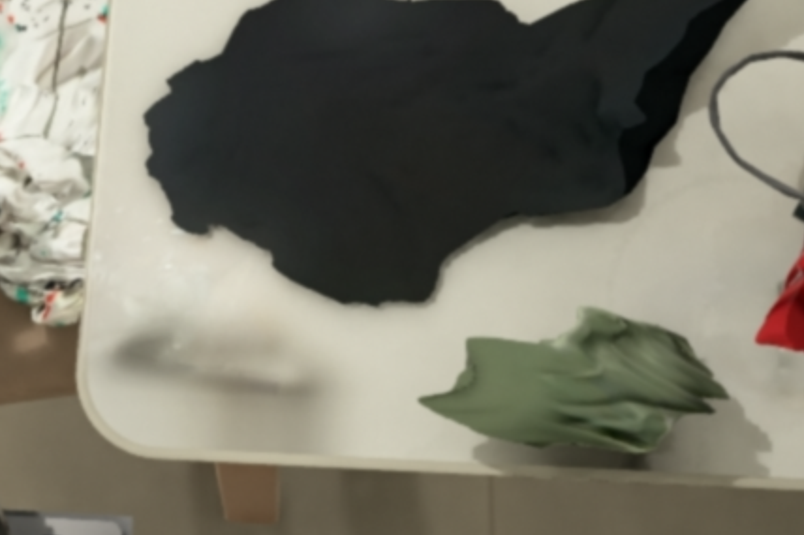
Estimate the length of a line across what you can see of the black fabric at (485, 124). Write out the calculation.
Physical size ≈ 40.1 cm
Endpoints: (148, 171), (683, 97)
Size in pixels = sqrt((683 - 148)^2 + (171 - 97)^2) = 540 px
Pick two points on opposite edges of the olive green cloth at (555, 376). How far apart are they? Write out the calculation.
Physical size ≈ 17.3 cm
Endpoints: (460, 372), (719, 384)
Size in pixels = sqrt((719 - 460)^2 + (384 - 372)^2) = 259 px
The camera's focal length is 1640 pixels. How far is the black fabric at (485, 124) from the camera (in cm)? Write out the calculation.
Depth = focal length * physical size / size in pixels = 1640 * 40.1 / 540 = 121.8 cm
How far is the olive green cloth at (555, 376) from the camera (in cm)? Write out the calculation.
Depth = focal length * physical size / size in pixels = 1640 * 17.3 / 259 = 109.5 cm
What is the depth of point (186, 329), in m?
1.191
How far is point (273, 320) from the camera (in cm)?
119.0
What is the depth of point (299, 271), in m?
1.195
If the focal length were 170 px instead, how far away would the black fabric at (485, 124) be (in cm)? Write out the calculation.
Depth = focal length * physical size / size in pixels = 170 * 40.1 / 540 = 12.6 cm
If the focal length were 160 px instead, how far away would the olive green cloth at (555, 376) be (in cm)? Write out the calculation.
Depth = focal length * physical size / size in pixels = 160 * 17.3 / 259 = 10.7 cm
